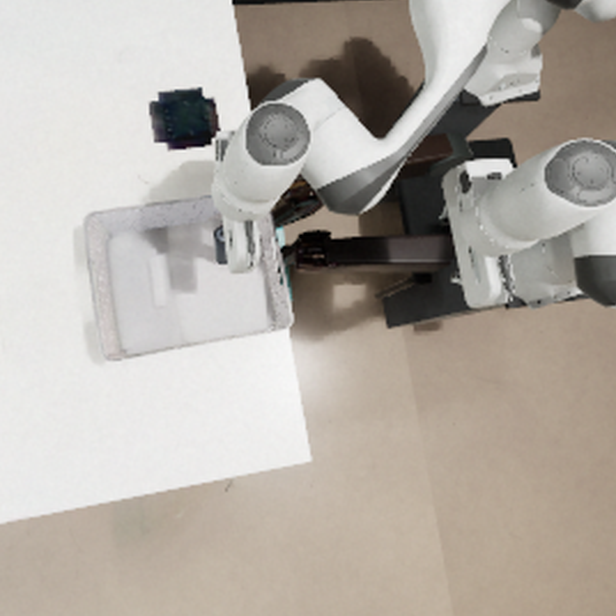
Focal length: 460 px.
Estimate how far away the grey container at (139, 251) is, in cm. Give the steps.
True size ≈ 29.7 cm
Edge pixels: (172, 200), (198, 344)
Size in the image = √((198 - 172)² + (344 - 200)²) = 146 px
Depth = focal length · true size / size in the image = 460 · 29.7 / 146 = 93.6 cm
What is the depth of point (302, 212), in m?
1.330
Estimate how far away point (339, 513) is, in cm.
163.8
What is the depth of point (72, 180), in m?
1.005
